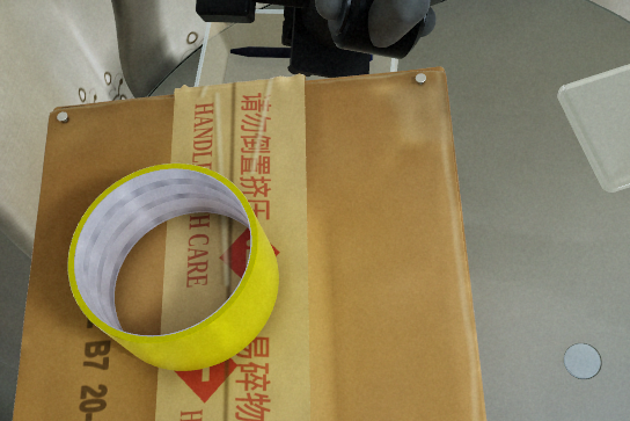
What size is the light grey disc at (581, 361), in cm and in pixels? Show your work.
Physical span: about 2.8 cm
Edge pixels: (581, 343), (581, 379)
Span in pixels = 379 - 343 = 36 px
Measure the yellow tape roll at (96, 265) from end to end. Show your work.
Physical span: about 9.5 cm
Edge pixels: (102, 192), (251, 341)
Span in pixels = sqrt((251 - 102)^2 + (341 - 192)^2) = 211 px
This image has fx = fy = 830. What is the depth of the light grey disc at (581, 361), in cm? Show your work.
Distance = focal length * physical span / span in pixels = 830 * 2.8 / 36 = 64.6 cm
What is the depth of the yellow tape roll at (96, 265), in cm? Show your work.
Distance = focal length * physical span / span in pixels = 830 * 9.5 / 211 = 37.4 cm
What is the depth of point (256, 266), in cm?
35.3
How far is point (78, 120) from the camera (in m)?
0.45
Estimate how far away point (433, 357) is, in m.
0.38
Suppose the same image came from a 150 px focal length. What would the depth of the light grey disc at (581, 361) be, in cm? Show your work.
Distance = focal length * physical span / span in pixels = 150 * 2.8 / 36 = 11.7 cm
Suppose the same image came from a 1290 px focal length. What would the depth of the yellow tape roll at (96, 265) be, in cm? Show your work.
Distance = focal length * physical span / span in pixels = 1290 * 9.5 / 211 = 58.1 cm
